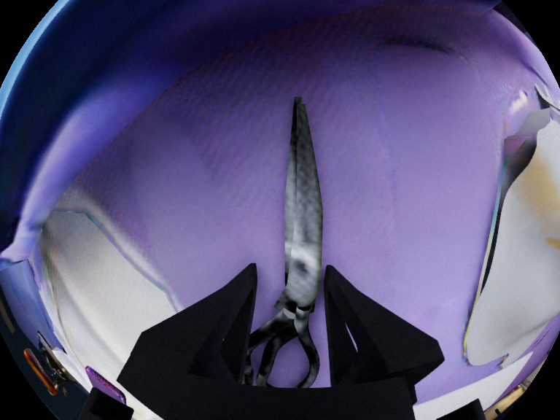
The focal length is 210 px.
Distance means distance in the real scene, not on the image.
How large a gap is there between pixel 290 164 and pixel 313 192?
18 millimetres

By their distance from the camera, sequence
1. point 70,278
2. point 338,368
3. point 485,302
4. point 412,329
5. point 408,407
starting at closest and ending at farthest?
point 408,407
point 412,329
point 338,368
point 485,302
point 70,278

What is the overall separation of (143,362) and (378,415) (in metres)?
0.054

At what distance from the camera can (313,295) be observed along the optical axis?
11.1cm

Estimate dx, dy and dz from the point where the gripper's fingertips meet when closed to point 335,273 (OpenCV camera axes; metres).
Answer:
(0.021, -0.005, -0.019)

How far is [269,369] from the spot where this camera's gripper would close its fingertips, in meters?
0.080

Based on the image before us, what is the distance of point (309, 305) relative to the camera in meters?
0.115

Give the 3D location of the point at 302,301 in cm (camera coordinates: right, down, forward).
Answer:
(1.3, 5.2, 11.1)

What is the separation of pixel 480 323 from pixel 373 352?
0.604ft

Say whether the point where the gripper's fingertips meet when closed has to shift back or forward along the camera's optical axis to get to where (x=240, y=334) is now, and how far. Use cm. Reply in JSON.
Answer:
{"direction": "back", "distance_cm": 2.7}

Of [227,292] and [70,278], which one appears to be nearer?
[227,292]

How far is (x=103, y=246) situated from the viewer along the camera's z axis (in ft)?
0.400

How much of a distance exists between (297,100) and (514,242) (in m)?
0.194

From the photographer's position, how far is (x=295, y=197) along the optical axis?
105mm

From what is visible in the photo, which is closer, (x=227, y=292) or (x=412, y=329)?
(x=412, y=329)

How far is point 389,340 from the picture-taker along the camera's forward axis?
0.044 m

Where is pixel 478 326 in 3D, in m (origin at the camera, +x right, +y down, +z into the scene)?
(0.183, 0.107, 0.110)

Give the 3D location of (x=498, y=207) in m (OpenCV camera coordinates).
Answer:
(0.162, -0.002, 0.095)

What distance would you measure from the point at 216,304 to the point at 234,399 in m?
0.037

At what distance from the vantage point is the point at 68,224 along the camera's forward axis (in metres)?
0.123

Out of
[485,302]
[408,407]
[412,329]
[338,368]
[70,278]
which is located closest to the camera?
[408,407]

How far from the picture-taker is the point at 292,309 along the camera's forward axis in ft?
0.369

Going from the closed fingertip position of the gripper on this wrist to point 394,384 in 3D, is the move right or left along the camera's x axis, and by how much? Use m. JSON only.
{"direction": "right", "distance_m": 0.019}

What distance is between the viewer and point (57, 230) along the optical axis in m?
0.127

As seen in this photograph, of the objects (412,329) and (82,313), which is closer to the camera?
(412,329)

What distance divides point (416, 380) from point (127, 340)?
0.732ft

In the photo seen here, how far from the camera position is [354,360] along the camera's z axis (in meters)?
0.076
